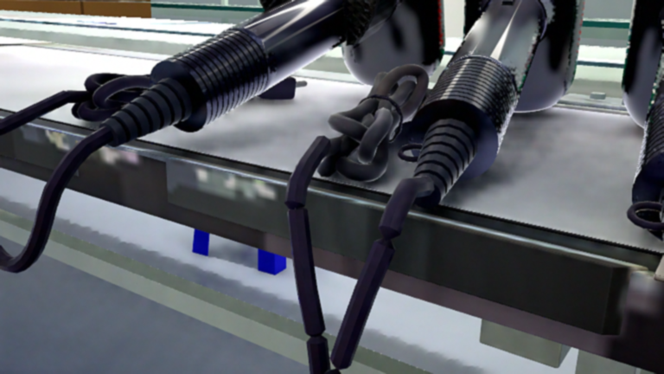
Along the viewing direction, how far away is the hair dryer at x=518, y=66?
A: 259 mm
B: 453 mm
Answer: A
Tell me how far into the scene the bundled power cord at x=365, y=132 sits, measured from the camera.
A: 78 mm
B: 47 mm
C: 219 mm
D: 131 mm
Answer: C
What is the depth value of pixel x=657, y=195?
A: 167 mm
B: 286 mm
C: 489 mm
D: 98 mm
Answer: A
Find the depth of pixel x=560, y=150.
A: 596 mm
B: 290 mm
C: 2529 mm
D: 1228 mm
Answer: B
the depth at pixel x=510, y=248?
A: 104 mm
B: 62 mm
C: 298 mm
D: 176 mm
Answer: D
How far is it from the bundled power cord at x=365, y=132 over to pixel x=239, y=49?
A: 89 mm
B: 166 mm
Answer: A
